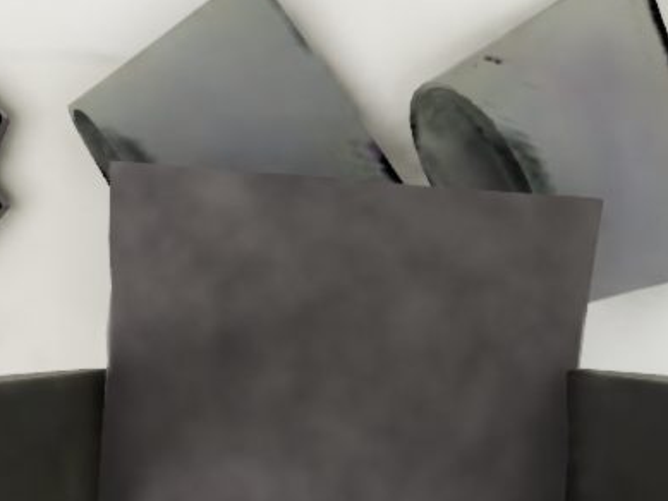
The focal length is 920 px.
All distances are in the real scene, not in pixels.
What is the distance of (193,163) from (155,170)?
0.130 feet

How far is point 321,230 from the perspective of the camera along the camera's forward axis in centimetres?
7.7

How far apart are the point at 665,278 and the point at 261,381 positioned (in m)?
0.074

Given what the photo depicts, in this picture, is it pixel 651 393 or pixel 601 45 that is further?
pixel 601 45

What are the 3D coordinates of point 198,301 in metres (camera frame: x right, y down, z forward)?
(-0.011, 0.004, 0.076)

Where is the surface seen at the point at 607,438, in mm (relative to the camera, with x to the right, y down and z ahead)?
(19, 13, 65)

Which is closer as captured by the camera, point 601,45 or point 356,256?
point 356,256

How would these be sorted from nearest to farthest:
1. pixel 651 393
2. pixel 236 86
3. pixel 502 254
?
pixel 651 393, pixel 502 254, pixel 236 86

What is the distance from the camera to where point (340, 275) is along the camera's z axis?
0.249 feet

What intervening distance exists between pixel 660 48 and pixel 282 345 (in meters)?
0.081

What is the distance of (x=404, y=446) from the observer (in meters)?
0.073

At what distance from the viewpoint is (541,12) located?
0.414 ft

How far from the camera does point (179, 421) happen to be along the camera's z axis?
7.4 centimetres

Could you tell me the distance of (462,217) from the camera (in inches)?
3.07

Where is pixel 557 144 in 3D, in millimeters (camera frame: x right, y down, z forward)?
(29, -14, 119)

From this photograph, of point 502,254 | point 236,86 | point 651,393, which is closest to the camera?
point 651,393

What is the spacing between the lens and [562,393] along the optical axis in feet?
0.250

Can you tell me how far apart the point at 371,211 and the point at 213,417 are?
0.84 inches

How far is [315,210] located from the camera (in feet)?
0.255

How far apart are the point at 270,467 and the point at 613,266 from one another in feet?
0.222

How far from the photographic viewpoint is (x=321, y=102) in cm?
12.7

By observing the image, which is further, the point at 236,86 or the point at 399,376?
the point at 236,86

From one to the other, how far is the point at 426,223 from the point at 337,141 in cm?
5.1
